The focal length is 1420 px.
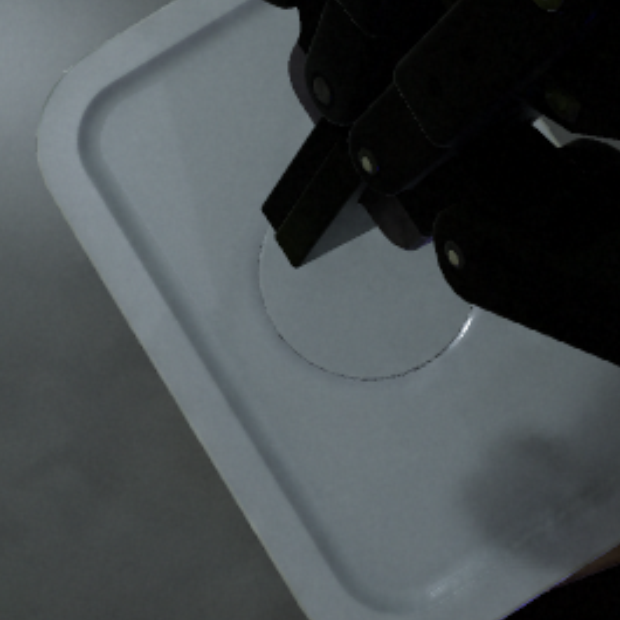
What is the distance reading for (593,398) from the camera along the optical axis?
0.318 m

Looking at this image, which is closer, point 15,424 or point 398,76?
point 398,76

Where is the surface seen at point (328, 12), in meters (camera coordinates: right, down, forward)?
(0.003, -0.040, 0.190)

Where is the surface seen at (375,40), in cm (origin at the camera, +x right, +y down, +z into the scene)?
(0.9, -3.5, 18.4)

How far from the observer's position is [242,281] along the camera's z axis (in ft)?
1.068

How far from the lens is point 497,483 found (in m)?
0.316

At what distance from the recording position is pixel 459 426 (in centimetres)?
31.8

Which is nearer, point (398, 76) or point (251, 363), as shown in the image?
point (398, 76)

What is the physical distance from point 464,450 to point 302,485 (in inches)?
1.44

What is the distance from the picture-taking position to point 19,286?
492mm

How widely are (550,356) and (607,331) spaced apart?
0.151 m

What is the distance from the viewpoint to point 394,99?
18.6cm

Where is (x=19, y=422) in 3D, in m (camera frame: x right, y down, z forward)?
(-0.099, 0.038, 0.484)

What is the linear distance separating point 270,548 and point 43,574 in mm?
184

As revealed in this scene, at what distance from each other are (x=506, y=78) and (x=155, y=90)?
187mm

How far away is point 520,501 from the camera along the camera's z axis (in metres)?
0.315

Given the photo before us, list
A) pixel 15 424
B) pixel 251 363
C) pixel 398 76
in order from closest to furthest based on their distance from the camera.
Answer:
1. pixel 398 76
2. pixel 251 363
3. pixel 15 424

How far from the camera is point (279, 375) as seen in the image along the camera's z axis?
32.2cm

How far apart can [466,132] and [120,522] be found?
1.073 feet

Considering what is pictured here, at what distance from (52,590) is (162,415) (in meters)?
0.068

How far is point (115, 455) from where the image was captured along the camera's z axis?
1.578 ft

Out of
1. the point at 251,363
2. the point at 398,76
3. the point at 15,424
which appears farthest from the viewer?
the point at 15,424
